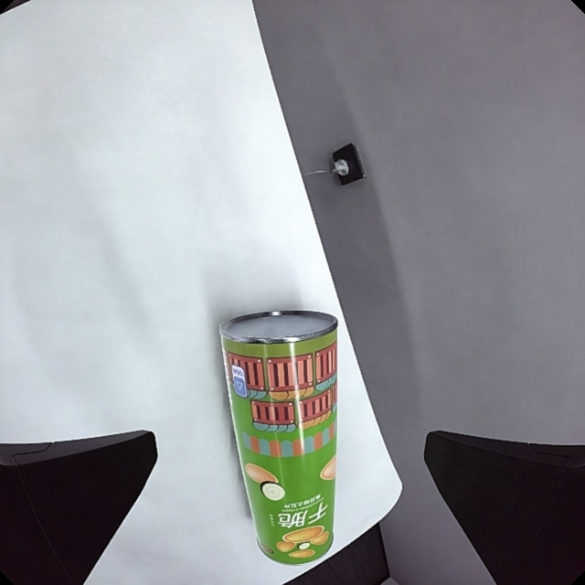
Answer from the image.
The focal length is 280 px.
(1) Could you figure out which of the spot at pixel <467, 393> and the spot at pixel <364, 249> is farther away? Reply in plain English.
Solution: In terms of distance to the camera, between the spot at pixel <467, 393> and the spot at pixel <364, 249> the larger belongs to the spot at pixel <364, 249>.
(2) For this image, is the spot at pixel <216, 557> less than 100 mm away from the camera?
Solution: No.
(3) Does the camera see the spot at pixel <414, 382> from a shorter distance than the spot at pixel <441, 175>?
Solution: No.
(4) Does the gap between the lens and the spot at pixel <513, 203> exceed 600 mm?
Solution: No.
(5) How far off is the spot at pixel <450, 535> from whoever took this picture? Use mm. Reply in plain English.
Solution: The distance from the camera to the spot at pixel <450, 535> is 687 mm.
(6) Work out how far the spot at pixel <467, 393> is from the spot at pixel <364, 249>. Use mm. Reply in plain English.
Solution: The Euclidean distance from the spot at pixel <467, 393> to the spot at pixel <364, 249> measures 426 mm.
